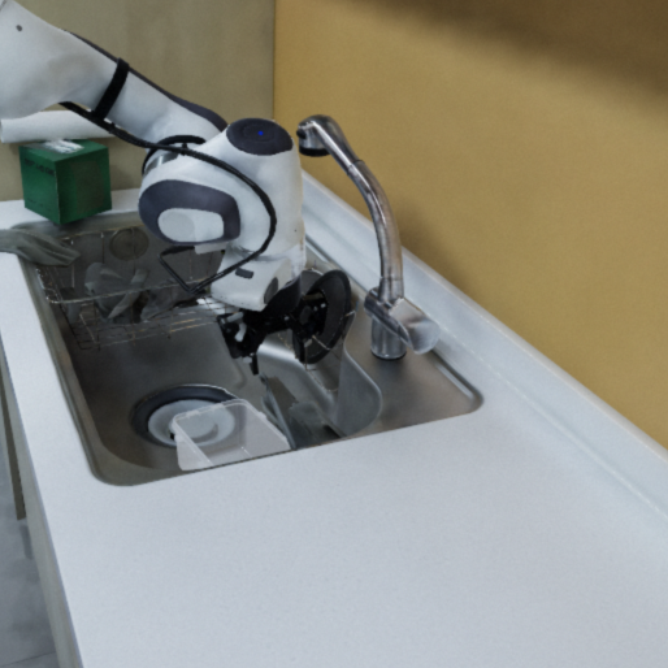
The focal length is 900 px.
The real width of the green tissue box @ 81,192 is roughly 0.16m.
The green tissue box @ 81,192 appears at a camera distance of 1.65m.
